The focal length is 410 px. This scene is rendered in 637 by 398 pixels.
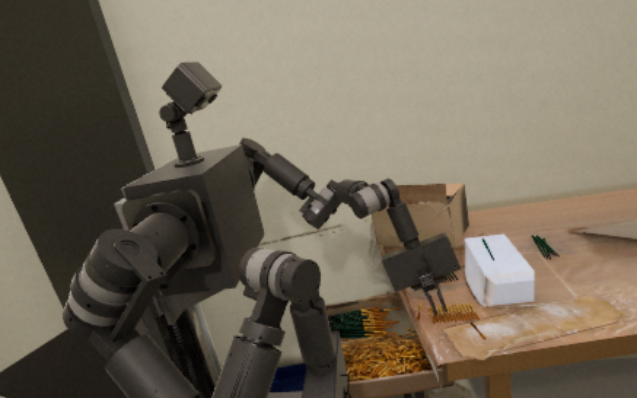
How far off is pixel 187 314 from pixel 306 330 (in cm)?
71.0

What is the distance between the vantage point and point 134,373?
530 millimetres

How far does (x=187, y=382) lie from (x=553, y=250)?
106.9cm

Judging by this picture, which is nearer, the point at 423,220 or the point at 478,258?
the point at 478,258

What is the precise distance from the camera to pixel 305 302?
1.676ft

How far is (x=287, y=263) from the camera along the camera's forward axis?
0.51 meters

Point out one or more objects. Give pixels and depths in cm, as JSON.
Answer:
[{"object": "brown cardboard strip", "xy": [526, 324], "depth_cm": 92.0}, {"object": "white box", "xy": [493, 289], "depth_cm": 99.9}, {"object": "flat carton", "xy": [631, 231], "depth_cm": 122.0}]

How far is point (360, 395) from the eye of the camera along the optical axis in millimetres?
1026

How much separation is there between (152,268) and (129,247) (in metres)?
0.05

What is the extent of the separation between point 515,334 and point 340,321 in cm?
60.3

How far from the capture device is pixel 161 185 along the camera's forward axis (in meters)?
0.78

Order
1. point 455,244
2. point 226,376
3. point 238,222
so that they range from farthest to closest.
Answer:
point 455,244 → point 238,222 → point 226,376

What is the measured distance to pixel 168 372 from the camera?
546 millimetres

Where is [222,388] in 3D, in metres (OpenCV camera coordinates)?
(-0.116, 0.229, 0.475)

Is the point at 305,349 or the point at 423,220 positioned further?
the point at 423,220

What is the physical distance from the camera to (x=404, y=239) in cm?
95.1

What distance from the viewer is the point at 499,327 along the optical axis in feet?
3.04

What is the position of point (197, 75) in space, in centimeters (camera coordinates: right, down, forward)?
(-23.9, -24.3, 81.6)
